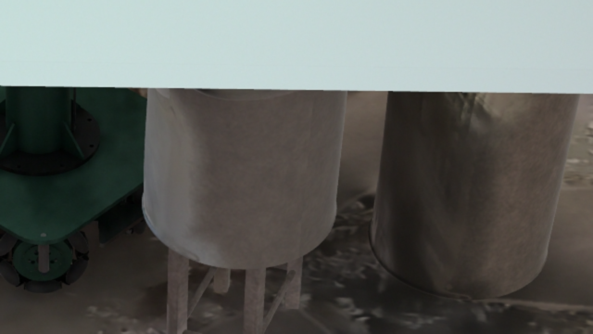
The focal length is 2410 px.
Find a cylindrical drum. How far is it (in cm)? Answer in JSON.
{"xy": [243, 198], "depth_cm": 437.2}
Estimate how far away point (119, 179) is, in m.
4.796
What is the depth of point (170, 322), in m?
4.637
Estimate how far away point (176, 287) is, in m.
4.571
